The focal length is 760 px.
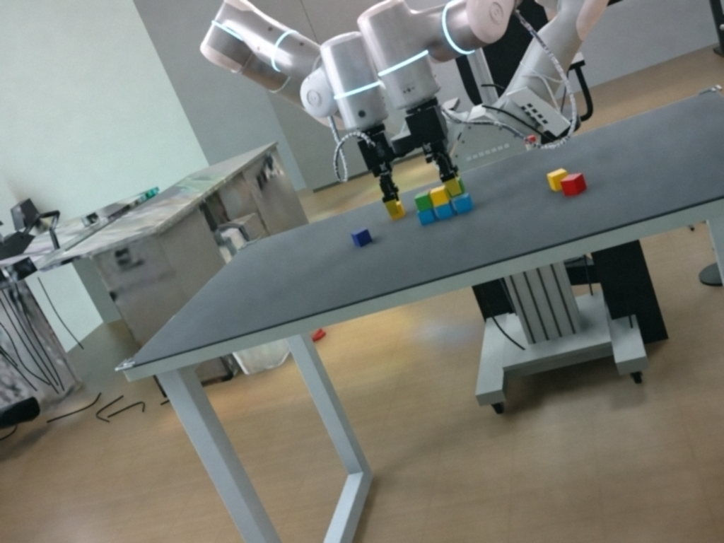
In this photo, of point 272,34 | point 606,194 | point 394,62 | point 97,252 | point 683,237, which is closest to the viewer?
point 606,194

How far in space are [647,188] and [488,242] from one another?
271 millimetres

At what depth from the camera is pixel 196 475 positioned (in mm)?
2643

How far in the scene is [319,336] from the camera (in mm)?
3390

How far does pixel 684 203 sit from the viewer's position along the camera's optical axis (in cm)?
111.9

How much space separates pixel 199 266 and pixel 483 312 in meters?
1.38

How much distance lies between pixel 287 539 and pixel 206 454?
667mm

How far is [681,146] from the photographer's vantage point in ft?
4.51

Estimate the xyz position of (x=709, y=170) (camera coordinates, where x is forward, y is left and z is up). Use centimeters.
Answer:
(120.7, -55.3, 16.1)

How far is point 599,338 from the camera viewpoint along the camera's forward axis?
86.15 inches

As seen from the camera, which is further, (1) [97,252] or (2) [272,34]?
(1) [97,252]

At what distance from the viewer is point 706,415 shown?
187.9 centimetres

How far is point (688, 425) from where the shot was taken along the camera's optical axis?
1.87 meters

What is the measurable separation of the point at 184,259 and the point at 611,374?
1.88 m

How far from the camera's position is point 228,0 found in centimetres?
188.5

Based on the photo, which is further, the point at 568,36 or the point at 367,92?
the point at 568,36

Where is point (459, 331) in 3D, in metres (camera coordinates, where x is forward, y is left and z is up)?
(2.906, -0.372, -0.229)

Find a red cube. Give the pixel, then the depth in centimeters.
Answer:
(569,183), 134.8 centimeters
